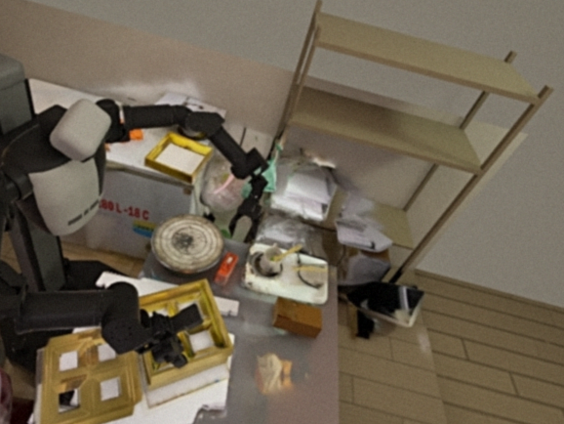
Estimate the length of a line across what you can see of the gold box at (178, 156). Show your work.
Real size ≈ 27.5 cm
Endpoints: (154, 147), (203, 166)
Apparent size = √((203 − 154)² + (166 − 147)²) = 53 px
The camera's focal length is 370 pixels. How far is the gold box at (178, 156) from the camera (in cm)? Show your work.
Depth = focal length × real size ÷ apparent size = 370 × 27.5 ÷ 53 = 192.0 cm
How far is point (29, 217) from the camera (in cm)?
113.6
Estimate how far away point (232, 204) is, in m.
2.10
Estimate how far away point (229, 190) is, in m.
2.17
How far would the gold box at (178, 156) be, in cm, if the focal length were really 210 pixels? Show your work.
Depth = focal length × real size ÷ apparent size = 210 × 27.5 ÷ 53 = 109.0 cm
